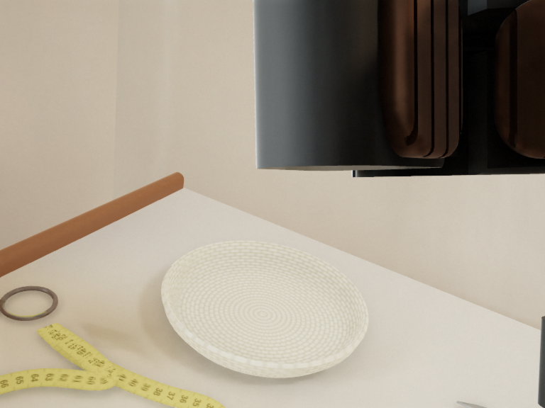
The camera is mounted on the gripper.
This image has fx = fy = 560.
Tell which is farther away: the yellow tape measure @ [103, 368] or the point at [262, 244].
point at [262, 244]
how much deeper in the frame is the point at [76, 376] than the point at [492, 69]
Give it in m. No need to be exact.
0.35
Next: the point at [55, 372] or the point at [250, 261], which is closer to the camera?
point at [55, 372]
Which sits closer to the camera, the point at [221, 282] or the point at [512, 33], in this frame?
point at [512, 33]
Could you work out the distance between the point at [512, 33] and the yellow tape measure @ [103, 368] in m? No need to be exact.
0.41
